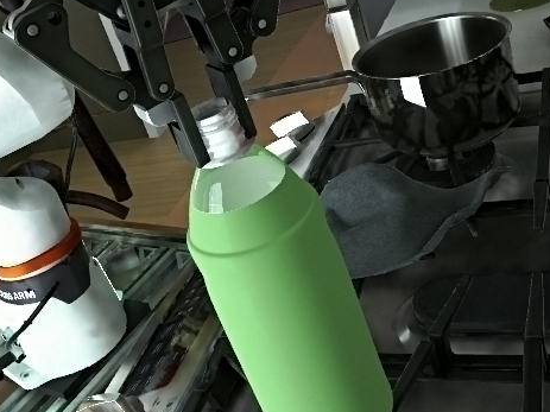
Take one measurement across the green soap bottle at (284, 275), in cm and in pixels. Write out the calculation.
Real size ≈ 6.8 cm
Edge pixels: (213, 307), (340, 251)
Size in pixels = √((340 - 213)² + (307 - 251)²) = 139 px
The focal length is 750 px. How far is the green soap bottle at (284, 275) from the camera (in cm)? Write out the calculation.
Depth = focal length · real size / size in pixels = 750 · 6.8 / 139 = 36.7 cm
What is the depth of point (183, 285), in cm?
84.6
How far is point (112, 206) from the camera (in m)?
1.175
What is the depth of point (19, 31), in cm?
29.6
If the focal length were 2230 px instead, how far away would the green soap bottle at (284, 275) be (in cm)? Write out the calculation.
Depth = focal length · real size / size in pixels = 2230 · 6.8 / 139 = 109.1 cm
